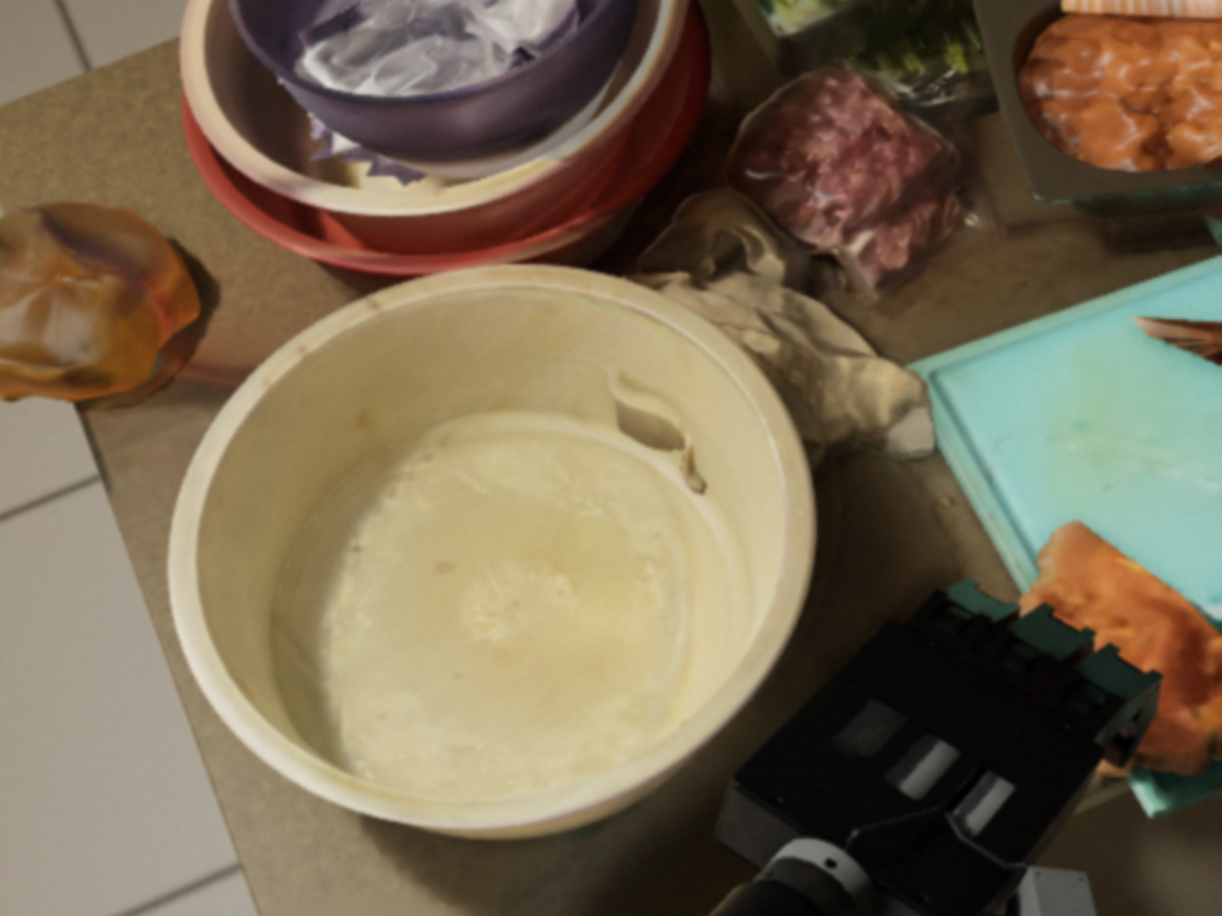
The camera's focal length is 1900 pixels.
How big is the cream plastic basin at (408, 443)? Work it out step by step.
True span ≈ 34.0 cm
Edges: (273, 766), (715, 323)
Span in pixels = √((715 - 273)² + (766 - 323)²) = 626 px
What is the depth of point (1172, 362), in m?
1.123
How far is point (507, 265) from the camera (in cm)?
109.1
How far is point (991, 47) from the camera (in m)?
1.192
